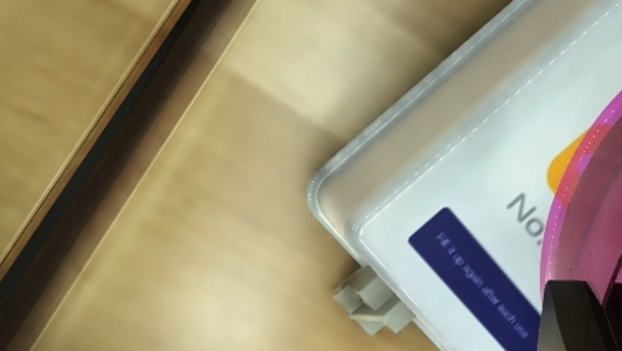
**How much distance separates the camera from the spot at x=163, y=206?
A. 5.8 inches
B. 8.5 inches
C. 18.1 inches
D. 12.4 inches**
B. 8.5 inches

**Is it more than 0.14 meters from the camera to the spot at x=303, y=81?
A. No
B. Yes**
B. Yes

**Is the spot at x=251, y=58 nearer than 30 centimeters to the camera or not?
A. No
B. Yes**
B. Yes

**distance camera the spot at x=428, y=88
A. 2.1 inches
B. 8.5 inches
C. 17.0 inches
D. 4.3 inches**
B. 8.5 inches

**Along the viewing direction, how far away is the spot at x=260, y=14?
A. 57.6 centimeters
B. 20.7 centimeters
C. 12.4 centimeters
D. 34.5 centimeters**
B. 20.7 centimeters

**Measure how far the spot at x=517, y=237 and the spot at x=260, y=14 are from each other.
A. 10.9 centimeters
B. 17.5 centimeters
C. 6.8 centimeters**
C. 6.8 centimeters

